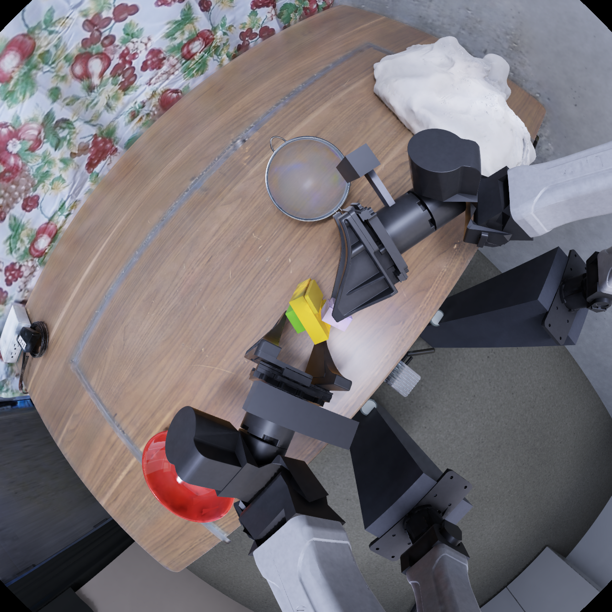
What's the distance from my viewpoint to the strainer at (296, 199)? Use a full sentence.
The strainer at (296, 199) lies at roughly 440 mm from the camera.

Could you figure out which of pixel (25, 216) and the yellow block at (300, 303) is farther away? Use a full sentence.
Of pixel (25, 216) and the yellow block at (300, 303), the one farther from the camera is pixel (25, 216).

If I'm looking through this camera, how far away is the pale lavender block at (324, 315)? Use a full sentence.
The camera is separated from the pale lavender block at (324, 315) by 331 mm.

how far away is pixel (166, 193) from the camera in this shot
Use a full sentence.
The distance from the camera to pixel (166, 193) is 472 mm.

Which is the more distant of pixel (187, 408) and pixel (78, 355)? Use a full sentence.
Of pixel (187, 408) and pixel (78, 355), the more distant from the viewpoint is pixel (78, 355).

Pixel (134, 79) nearer to the lens than pixel (475, 496)? Reply YES or NO.
YES

how far away is the strainer at (296, 199) from the pale lavender block at (324, 315)
Use a full sentence.
The real-world distance between the pale lavender block at (324, 315) and the strainer at (296, 199) is approximately 218 mm.

I'd like the distance from the camera to pixel (466, 549). Use a full sentence.
Pixel (466, 549) lies at roughly 1026 mm from the camera.

